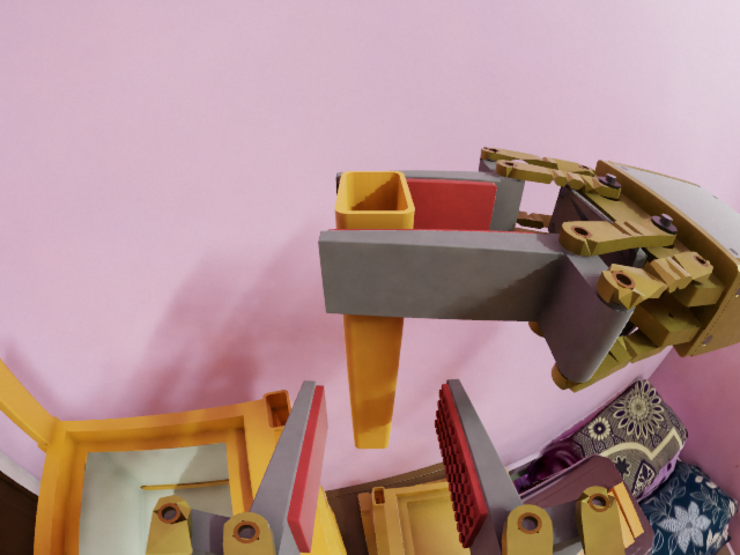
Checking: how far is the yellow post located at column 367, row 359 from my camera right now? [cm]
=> 11.2 cm
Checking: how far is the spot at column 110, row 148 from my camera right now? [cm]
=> 16.1 cm
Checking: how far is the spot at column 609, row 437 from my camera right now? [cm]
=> 75.6 cm
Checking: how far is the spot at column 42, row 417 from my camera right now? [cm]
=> 17.8 cm
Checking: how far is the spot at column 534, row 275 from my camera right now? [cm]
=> 7.5 cm
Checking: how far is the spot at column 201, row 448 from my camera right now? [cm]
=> 27.7 cm
